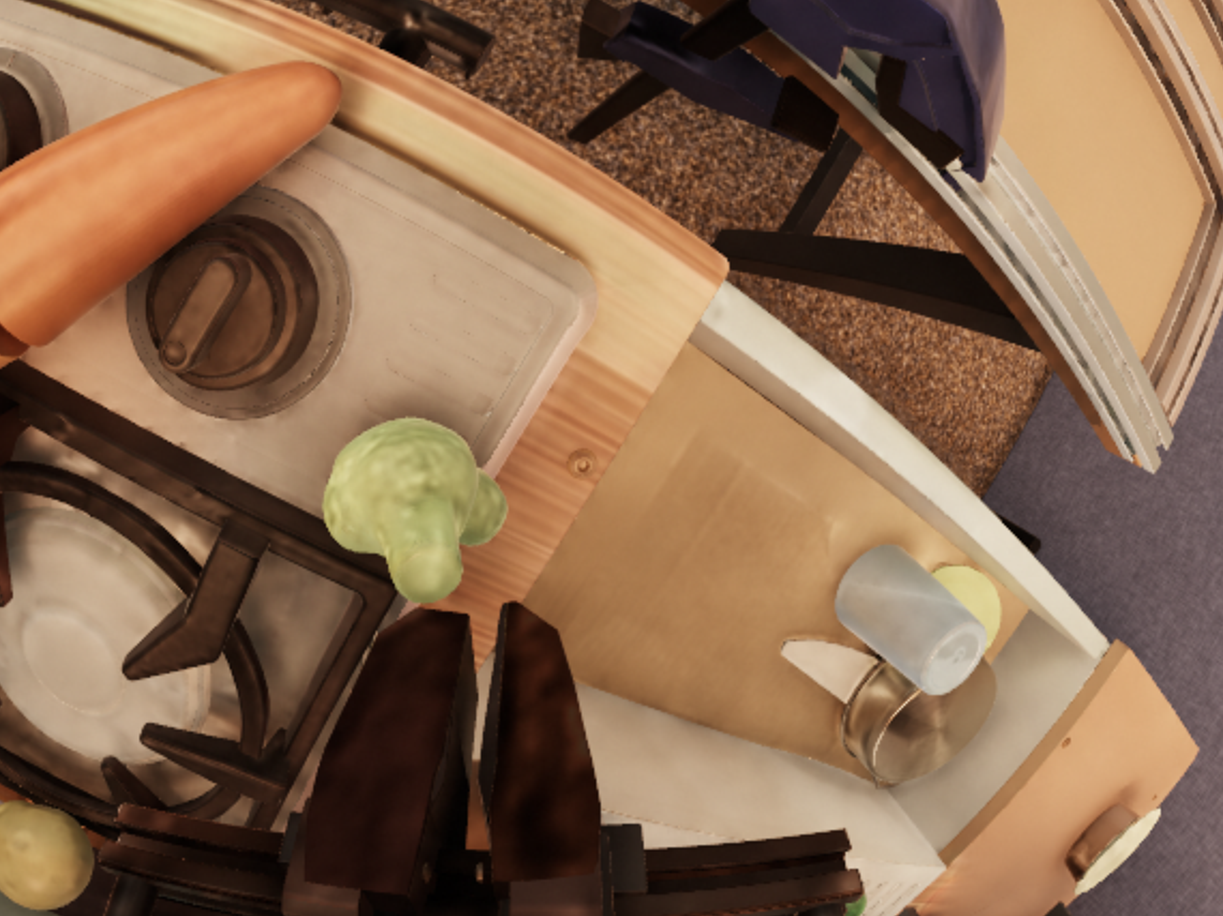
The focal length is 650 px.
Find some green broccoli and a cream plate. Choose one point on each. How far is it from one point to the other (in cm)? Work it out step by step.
Green broccoli: at (415, 511), depth ≈ 10.5 cm
Cream plate: at (1097, 869), depth ≈ 32.8 cm
Difference in the image plane ≈ 54.9 cm
Depth difference = 32.8 - 10.5 = 22.3 cm
Straight-line distance = √(difference in the image plane² + depth difference²) = √(54.9² + 22.3²) = 59.3 cm
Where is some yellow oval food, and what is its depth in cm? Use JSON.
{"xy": [52, 846], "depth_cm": 12.5}
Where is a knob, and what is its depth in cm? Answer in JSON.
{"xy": [234, 324], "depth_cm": 10.4}
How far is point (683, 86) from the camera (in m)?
0.16
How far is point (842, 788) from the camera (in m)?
0.32
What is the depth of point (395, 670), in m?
0.08
